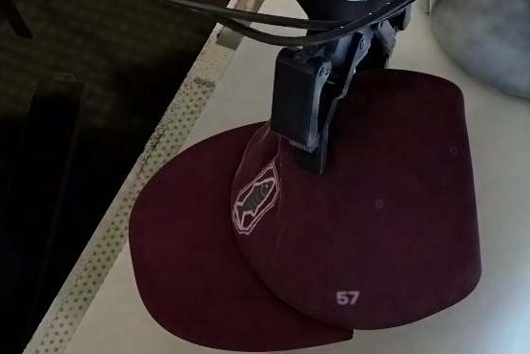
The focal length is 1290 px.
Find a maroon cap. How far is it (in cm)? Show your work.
Location: (230, 259)
Opposite edges: (129, 251), (473, 182)
Size in the image = √((473 − 129)² + (251 − 182)²) = 351 px
Physical size ≈ 25.1 cm
Distance = focal length × physical size ÷ size in the image = 1290 × 25.1 ÷ 351 = 92.2 cm
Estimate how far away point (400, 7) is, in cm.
71.2
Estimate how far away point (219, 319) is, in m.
0.879
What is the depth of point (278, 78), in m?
0.776
